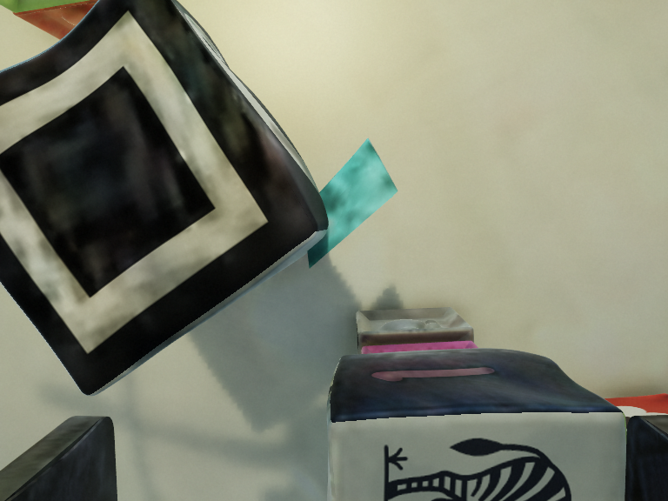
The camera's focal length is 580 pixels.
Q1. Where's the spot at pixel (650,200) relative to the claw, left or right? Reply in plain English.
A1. Measured against the claw, the spot at pixel (650,200) lies right.

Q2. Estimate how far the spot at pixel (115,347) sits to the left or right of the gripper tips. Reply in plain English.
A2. To be in line with the spot at pixel (115,347), the fingertips should slide 60 millimeters left.

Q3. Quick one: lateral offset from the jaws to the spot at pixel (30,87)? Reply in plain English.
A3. The TCP must translate sideways to align with the spot at pixel (30,87), by 78 millimeters left.

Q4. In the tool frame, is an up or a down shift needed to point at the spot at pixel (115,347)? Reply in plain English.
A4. In the tool frame, pointing straight at the spot at pixel (115,347) requires the gripper to move up.

